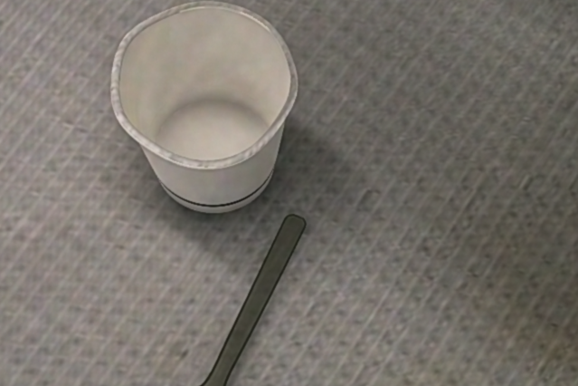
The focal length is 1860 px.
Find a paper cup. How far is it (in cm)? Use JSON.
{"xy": [202, 75], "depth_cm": 80.8}
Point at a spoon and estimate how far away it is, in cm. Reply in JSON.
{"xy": [253, 304], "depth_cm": 77.9}
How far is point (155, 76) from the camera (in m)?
0.791
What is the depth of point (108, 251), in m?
0.796
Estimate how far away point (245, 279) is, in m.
0.790
